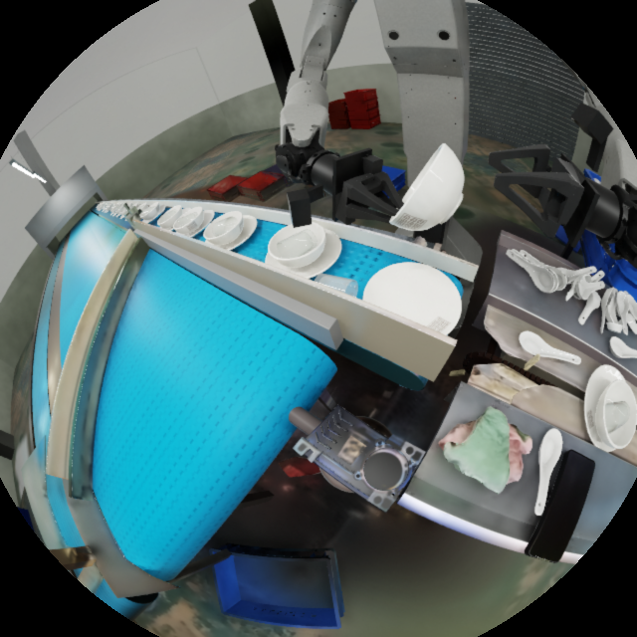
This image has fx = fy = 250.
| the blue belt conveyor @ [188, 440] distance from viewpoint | 331 millimetres |
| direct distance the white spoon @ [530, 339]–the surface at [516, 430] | 173 millimetres |
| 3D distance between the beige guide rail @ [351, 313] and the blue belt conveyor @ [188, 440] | 331 millimetres |
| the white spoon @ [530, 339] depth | 310 millimetres |
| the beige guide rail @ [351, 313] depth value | 281 millimetres |
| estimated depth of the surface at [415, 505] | 220 millimetres |
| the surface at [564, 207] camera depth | 120 millimetres |
